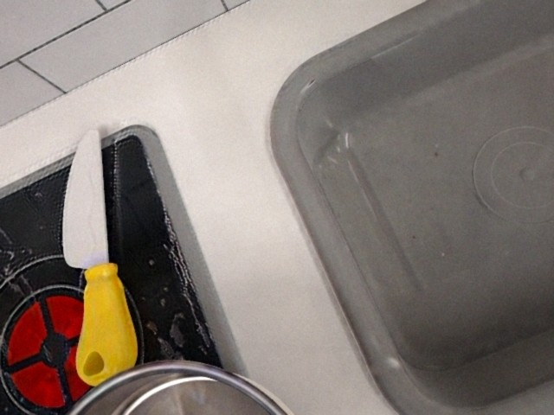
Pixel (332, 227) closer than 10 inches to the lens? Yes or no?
yes
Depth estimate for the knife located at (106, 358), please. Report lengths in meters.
~0.187 meters
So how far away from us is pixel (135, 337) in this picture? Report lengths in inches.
~7.8 inches
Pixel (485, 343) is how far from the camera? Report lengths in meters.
~0.241 meters
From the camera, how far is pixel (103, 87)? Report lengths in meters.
~0.241 meters
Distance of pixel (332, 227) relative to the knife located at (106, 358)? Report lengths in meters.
~0.111 meters
